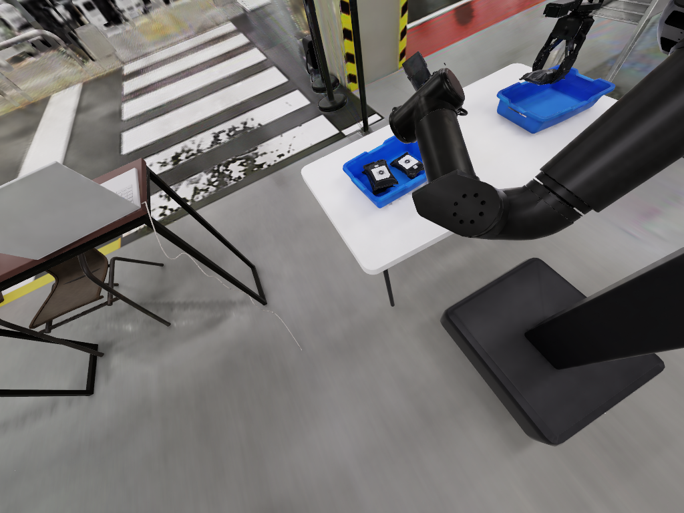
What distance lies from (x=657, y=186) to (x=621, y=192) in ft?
7.116

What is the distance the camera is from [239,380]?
137.0 cm

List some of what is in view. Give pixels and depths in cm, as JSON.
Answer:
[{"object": "blue bin", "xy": [576, 95], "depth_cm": 95.0}, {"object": "flat panel", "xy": [63, 202], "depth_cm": 62.2}, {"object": "desk", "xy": [9, 265], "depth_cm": 73.8}, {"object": "chair", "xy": [83, 285], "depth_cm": 140.1}]

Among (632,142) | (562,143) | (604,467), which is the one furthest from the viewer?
(604,467)

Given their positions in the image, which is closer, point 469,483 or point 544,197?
point 544,197

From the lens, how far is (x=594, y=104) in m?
0.930

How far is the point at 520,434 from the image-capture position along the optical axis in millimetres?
1057

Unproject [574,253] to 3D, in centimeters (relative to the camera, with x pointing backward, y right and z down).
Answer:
(-140.7, 137.8, -1.8)

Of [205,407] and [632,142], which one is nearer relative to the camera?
[632,142]

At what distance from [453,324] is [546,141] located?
2.661ft

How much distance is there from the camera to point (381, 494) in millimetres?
1036

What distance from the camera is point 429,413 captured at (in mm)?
1147

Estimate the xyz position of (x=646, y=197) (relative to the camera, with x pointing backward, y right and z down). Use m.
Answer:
(-1.504, 1.930, -0.374)

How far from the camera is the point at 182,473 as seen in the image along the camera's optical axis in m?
1.195

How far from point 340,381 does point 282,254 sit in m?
0.942

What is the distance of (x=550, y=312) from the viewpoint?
1.050 metres

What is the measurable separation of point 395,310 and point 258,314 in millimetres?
876

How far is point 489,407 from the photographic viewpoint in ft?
3.679
